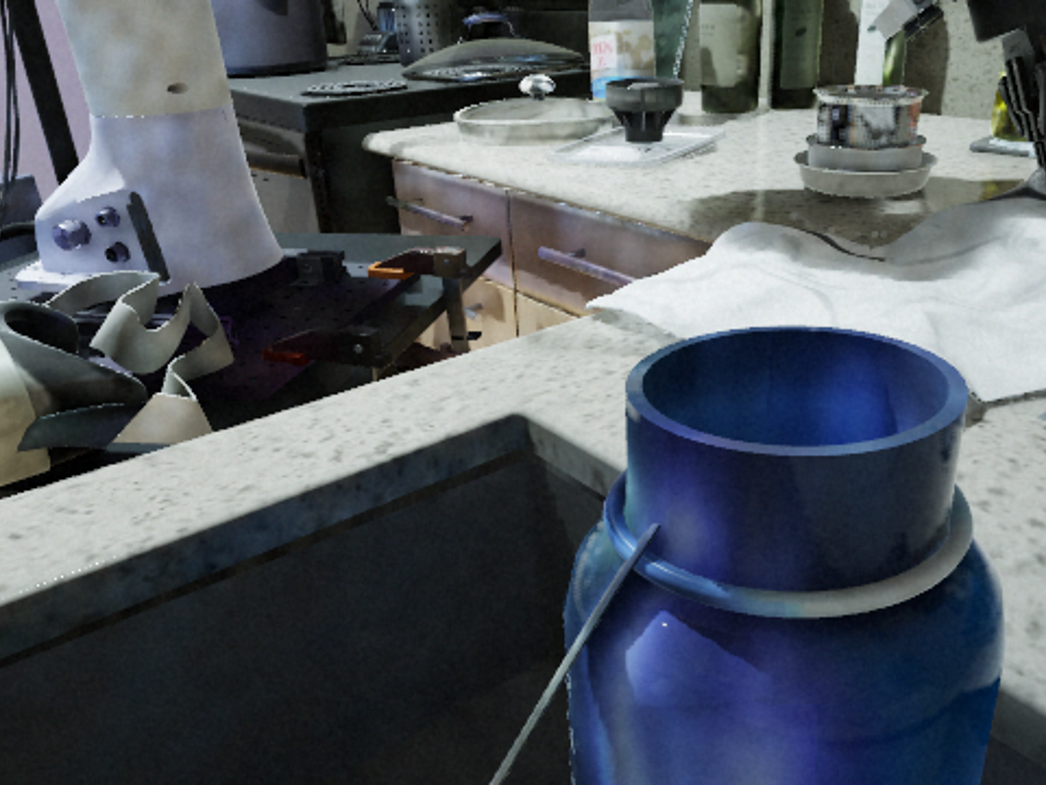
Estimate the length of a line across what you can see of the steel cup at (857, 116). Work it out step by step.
Physical size ≈ 9.0 cm
Edges: (817, 116), (919, 116)
Size in pixels = 919 - 817 = 102 px
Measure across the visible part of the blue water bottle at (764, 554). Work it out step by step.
Physical size ≈ 8.7 cm
Edges: (575, 554), (988, 554)
Size in pixels = 988 - 575 = 413 px
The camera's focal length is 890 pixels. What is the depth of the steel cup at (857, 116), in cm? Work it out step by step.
Depth = focal length * physical size / size in pixels = 890 * 9.0 / 102 = 78.5 cm
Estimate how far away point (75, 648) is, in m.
0.33
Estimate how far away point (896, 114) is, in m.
0.79
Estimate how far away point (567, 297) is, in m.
1.03
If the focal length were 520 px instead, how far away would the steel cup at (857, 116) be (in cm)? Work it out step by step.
Depth = focal length * physical size / size in pixels = 520 * 9.0 / 102 = 45.9 cm
